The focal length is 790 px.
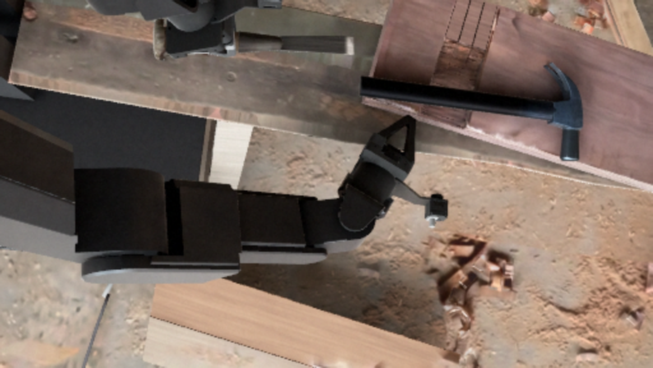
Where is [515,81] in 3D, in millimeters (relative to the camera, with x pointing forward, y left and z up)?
(1079, -260, 141)

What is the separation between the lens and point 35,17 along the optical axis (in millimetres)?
1048

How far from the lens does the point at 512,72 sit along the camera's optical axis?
1080 mm

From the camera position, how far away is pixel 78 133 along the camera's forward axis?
3.997 ft

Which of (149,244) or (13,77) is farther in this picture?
(13,77)

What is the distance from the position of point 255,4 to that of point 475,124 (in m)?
0.38

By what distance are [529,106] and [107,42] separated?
573 millimetres

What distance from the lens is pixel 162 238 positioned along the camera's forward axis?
0.81 metres

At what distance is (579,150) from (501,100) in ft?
0.45

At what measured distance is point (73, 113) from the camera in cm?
121.9

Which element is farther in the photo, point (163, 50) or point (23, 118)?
point (23, 118)

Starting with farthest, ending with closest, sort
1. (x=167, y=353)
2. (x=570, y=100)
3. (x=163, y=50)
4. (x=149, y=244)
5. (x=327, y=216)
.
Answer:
(x=167, y=353) → (x=570, y=100) → (x=327, y=216) → (x=163, y=50) → (x=149, y=244)

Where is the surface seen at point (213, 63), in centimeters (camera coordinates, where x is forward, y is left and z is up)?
(107.5, 15.4, 16.5)

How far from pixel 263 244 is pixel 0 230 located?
340mm

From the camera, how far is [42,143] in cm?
62.1

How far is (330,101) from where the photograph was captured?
1.09m

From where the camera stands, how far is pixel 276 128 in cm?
108.0
